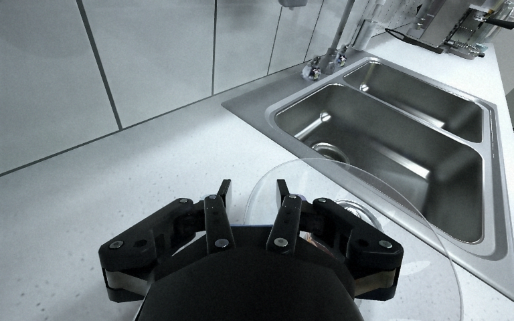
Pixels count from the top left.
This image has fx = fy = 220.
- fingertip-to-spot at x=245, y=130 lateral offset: left by 2.0 cm
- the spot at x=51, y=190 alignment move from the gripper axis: left by 25.6 cm, down by 3.2 cm
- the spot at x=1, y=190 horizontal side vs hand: left
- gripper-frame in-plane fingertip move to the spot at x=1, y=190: left by 30.6 cm, down by 2.8 cm
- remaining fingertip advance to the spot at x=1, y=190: 6.3 cm
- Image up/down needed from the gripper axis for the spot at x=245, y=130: up
